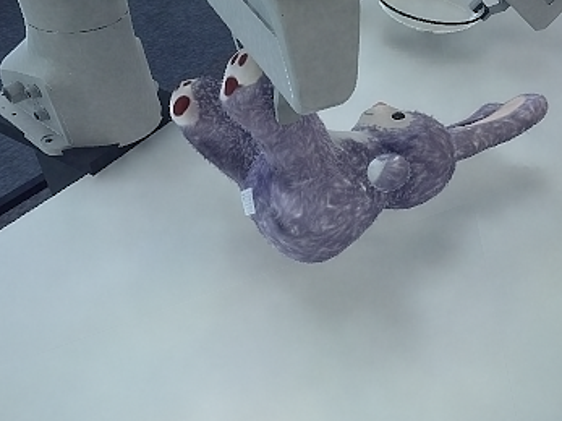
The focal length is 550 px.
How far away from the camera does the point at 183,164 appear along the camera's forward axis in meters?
0.698

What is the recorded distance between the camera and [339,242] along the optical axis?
1.545 ft

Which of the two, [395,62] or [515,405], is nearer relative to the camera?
[515,405]

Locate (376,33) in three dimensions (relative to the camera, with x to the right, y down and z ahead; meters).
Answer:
(0.167, -0.306, 0.964)

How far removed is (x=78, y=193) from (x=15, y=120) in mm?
151

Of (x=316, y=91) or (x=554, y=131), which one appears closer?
(x=316, y=91)

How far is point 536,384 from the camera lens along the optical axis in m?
0.468

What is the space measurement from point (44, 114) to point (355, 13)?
50.5 centimetres

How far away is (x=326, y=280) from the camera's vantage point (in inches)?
21.99

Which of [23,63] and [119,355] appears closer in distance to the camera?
[119,355]

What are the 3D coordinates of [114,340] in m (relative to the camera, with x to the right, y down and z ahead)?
(-0.150, 0.118, 0.511)

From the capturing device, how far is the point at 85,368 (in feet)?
1.611

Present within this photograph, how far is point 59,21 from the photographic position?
0.606 meters

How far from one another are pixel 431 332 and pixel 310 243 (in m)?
0.154

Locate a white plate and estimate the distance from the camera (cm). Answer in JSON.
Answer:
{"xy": [446, 8], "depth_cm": 93.4}

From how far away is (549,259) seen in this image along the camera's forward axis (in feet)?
1.887

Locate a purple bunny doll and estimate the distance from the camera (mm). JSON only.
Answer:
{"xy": [395, 159], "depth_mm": 424}

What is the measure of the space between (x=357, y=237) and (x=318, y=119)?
115 millimetres

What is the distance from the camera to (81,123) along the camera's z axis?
0.677m
